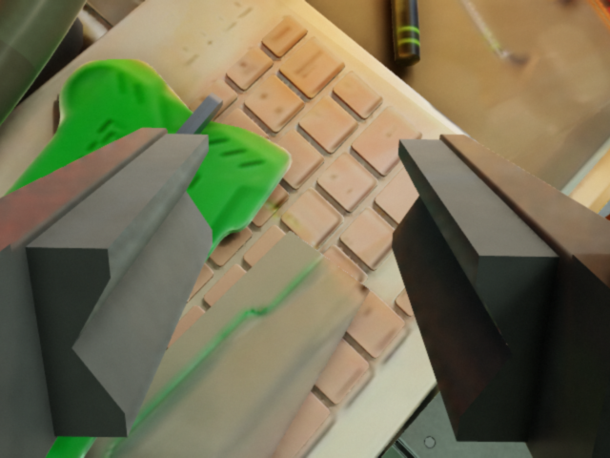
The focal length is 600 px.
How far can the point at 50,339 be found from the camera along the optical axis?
5.8 centimetres

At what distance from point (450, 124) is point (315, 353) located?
0.284 feet

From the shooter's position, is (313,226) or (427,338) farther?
(313,226)

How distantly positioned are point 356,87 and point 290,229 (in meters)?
0.052

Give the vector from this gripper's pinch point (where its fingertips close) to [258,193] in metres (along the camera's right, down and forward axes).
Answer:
(-0.013, -0.004, 0.065)

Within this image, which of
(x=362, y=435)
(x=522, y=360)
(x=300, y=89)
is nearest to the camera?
(x=522, y=360)

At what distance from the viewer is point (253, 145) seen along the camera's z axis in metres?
0.180

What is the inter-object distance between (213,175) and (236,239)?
2.0 cm

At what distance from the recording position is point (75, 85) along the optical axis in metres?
0.182

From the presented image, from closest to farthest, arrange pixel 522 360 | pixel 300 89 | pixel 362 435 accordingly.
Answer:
1. pixel 522 360
2. pixel 362 435
3. pixel 300 89

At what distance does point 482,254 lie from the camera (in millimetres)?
55

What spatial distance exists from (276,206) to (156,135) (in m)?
0.082

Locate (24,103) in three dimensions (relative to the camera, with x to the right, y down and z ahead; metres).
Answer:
(-0.086, -0.038, 0.184)

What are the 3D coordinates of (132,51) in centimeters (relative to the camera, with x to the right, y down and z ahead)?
(-5.5, -5.7, 19.1)

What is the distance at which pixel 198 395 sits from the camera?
0.163 m

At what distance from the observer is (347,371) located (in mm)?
170

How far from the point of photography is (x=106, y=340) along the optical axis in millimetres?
64

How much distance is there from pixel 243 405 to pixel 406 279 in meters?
0.085

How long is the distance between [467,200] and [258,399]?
110mm

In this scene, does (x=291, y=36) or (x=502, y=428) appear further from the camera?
(x=291, y=36)

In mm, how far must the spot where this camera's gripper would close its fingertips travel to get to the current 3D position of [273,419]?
79

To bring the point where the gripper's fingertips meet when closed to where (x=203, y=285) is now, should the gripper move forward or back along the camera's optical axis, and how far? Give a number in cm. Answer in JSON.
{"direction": "forward", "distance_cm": 6.3}

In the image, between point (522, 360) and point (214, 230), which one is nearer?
point (522, 360)

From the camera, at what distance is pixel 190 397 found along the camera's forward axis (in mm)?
163

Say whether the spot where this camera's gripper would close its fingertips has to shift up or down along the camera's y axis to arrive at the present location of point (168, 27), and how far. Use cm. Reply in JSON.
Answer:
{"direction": "up", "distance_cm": 5.9}

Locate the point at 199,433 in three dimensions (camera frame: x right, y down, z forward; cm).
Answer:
(-2.8, 5.5, 16.1)

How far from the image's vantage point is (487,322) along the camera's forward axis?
0.216ft
